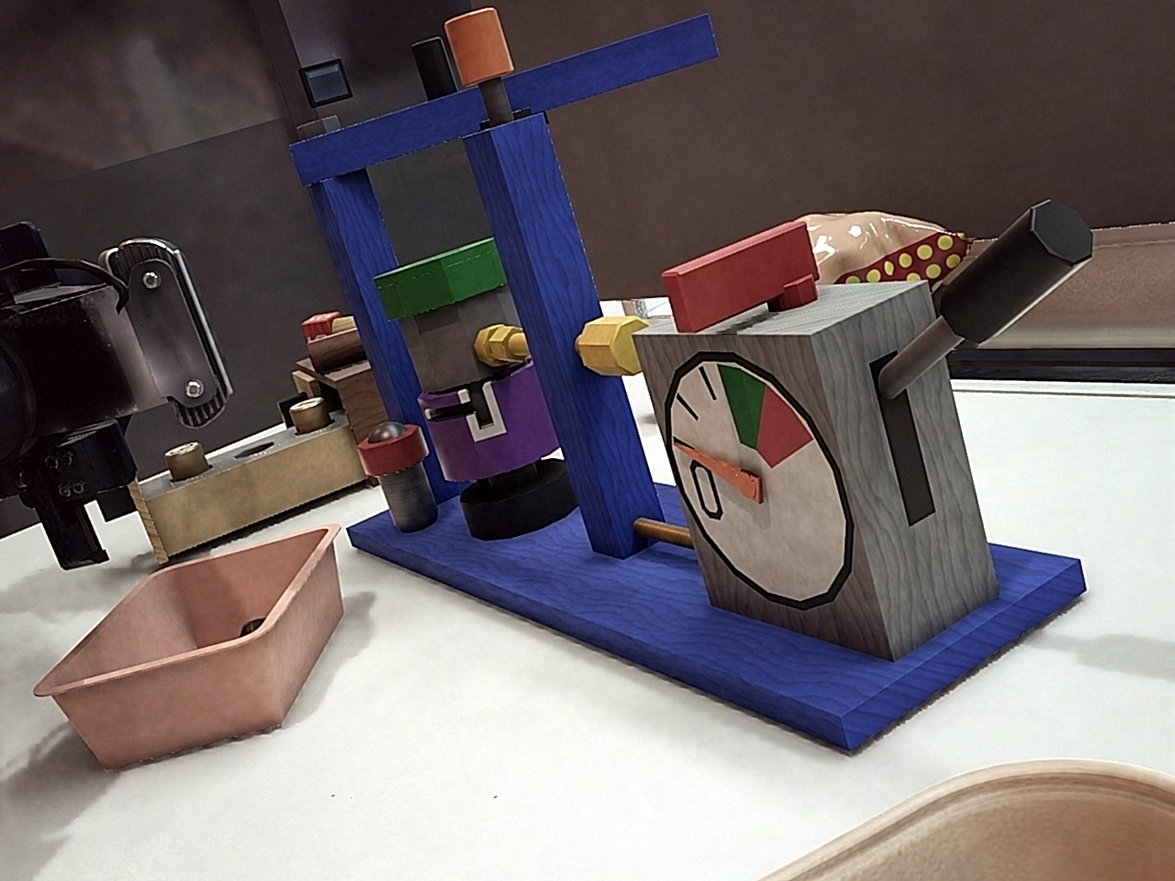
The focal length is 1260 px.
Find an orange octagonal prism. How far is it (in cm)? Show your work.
Position in the image: (481, 62)
Opposite edges: (460, 77), (511, 61)
Size in the image = √((511 - 460)² + (77 - 61)²) = 53 px
Physical size ≈ 2.1 cm
Depth = focal length · physical size / size in the image = 1260 · 2.1 / 53 = 49.9 cm
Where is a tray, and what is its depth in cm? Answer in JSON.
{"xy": [184, 690], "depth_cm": 51.4}
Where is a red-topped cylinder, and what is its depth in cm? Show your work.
Position in the image: (398, 473)
Opposite edges: (382, 423), (421, 529)
Size in the image = √((421 - 382)² + (529 - 423)²) = 113 px
Physical size ≈ 6.1 cm
Depth = focal length · physical size / size in the image = 1260 · 6.1 / 113 = 68.0 cm
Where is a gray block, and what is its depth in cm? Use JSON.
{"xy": [788, 514], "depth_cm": 41.0}
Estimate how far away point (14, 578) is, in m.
0.92
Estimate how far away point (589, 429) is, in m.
0.54
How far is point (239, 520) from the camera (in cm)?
83.7
